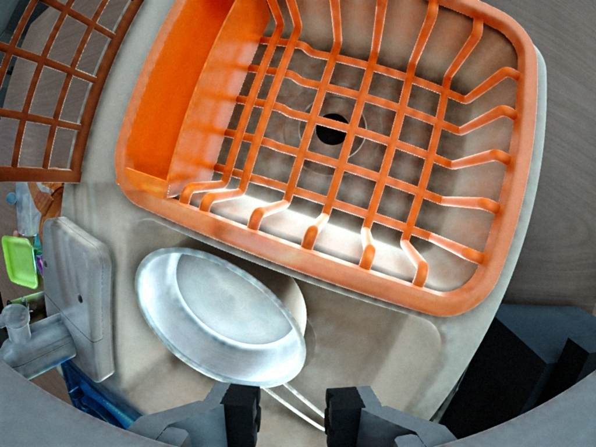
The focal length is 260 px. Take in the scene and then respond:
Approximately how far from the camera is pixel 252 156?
4.68 inches

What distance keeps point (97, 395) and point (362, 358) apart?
0.194m

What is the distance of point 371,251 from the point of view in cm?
8.4

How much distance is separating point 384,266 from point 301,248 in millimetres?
32

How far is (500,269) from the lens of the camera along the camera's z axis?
0.230ft

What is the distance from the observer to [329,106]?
0.142 metres

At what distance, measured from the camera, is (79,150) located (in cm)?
10.5

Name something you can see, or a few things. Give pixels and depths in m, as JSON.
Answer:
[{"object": "orange dish rack", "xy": [185, 81], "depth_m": 0.111}, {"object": "green tray", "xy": [20, 274], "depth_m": 0.279}, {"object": "pan", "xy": [258, 322], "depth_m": 0.149}]

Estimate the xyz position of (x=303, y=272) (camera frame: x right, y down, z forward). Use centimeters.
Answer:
(0.2, 1.5, 8.3)

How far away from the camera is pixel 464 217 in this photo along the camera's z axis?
0.104m

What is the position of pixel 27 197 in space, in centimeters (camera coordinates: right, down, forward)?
(-46.8, -4.6, 28.2)

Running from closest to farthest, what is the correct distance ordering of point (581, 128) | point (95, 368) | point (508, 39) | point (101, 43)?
point (508, 39), point (95, 368), point (581, 128), point (101, 43)

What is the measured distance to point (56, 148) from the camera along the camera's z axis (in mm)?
259

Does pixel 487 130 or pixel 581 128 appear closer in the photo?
pixel 487 130

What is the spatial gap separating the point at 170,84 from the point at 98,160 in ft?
0.182

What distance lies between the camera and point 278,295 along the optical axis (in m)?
0.107

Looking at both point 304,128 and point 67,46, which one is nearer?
point 304,128

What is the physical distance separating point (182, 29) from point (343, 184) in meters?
0.116
